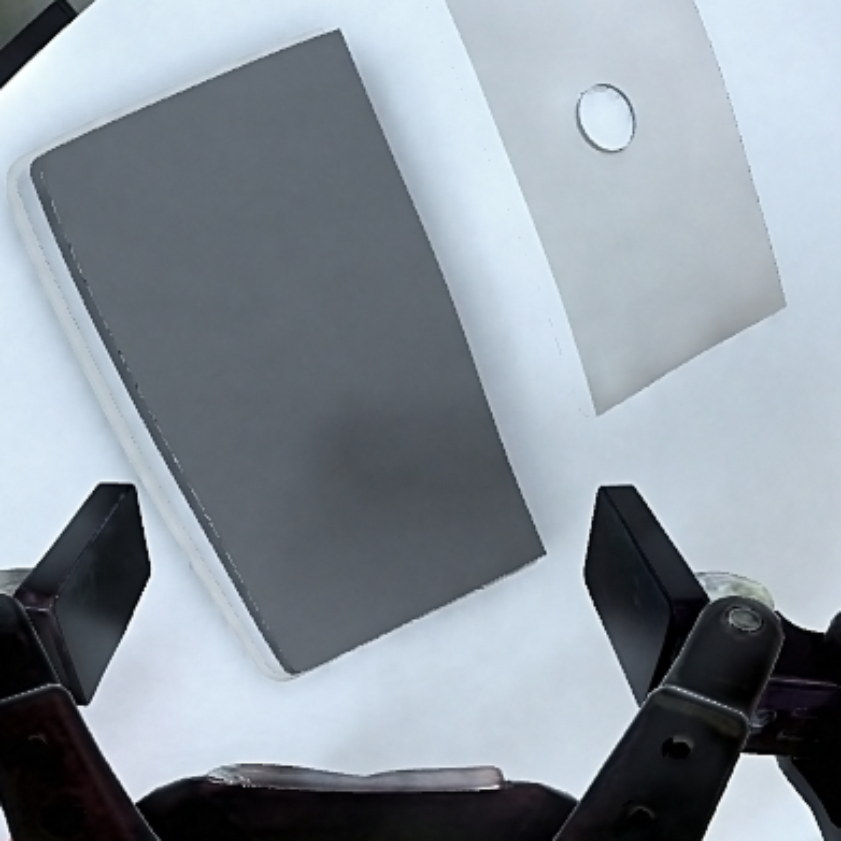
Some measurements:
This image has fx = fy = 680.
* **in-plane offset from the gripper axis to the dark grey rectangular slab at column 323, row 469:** 1.2 cm to the left / 1.6 cm down.
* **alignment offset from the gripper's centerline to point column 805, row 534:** 18.3 cm to the right / 7.9 cm down.
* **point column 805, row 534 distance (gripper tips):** 21.8 cm.
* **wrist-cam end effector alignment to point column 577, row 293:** 6.4 cm to the right / 2.3 cm up.
